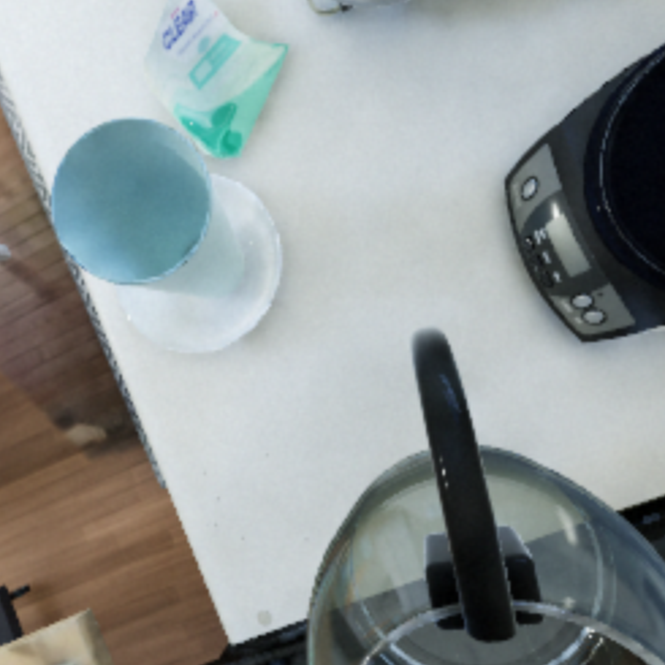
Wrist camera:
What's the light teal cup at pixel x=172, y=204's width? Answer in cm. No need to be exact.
9 cm
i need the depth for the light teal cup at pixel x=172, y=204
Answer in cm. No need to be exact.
30 cm
